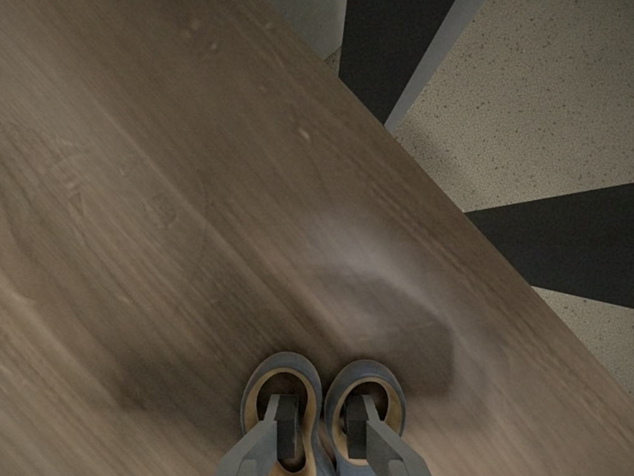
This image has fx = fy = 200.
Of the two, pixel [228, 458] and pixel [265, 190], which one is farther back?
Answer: Pixel [265, 190].
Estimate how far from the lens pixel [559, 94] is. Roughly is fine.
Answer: 38 inches.
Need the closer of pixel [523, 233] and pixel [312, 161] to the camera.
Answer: Pixel [312, 161].
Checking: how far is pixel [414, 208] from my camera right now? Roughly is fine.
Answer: 4 inches.
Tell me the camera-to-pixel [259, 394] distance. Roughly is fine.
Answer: 4 inches.
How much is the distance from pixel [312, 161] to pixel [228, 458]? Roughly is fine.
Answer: 5 inches.
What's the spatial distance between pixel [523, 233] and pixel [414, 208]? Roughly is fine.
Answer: 18 inches.
